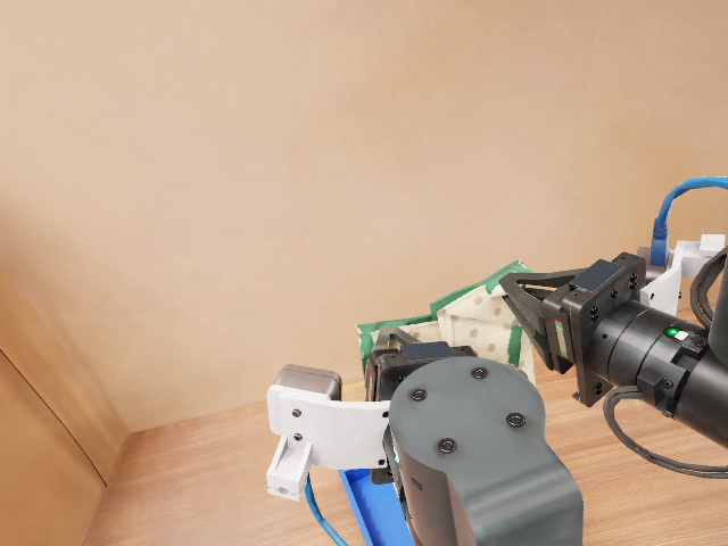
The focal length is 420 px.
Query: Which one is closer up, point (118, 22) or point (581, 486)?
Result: point (118, 22)
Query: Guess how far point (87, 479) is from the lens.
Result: roughly 67.5 cm
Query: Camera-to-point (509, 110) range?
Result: roughly 58.2 cm
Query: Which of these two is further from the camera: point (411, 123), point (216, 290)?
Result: point (216, 290)
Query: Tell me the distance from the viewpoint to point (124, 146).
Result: roughly 53.5 cm
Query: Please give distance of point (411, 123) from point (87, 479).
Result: roughly 74.2 cm
